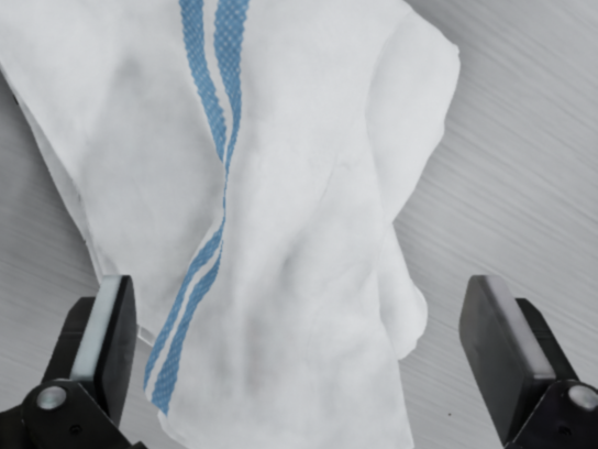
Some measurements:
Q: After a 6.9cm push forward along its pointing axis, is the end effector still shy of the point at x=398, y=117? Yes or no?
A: no
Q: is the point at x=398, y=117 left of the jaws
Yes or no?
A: no
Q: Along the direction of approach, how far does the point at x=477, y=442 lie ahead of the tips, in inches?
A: roughly 2.9in
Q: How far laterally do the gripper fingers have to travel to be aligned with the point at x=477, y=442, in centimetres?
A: 10.6cm to the right
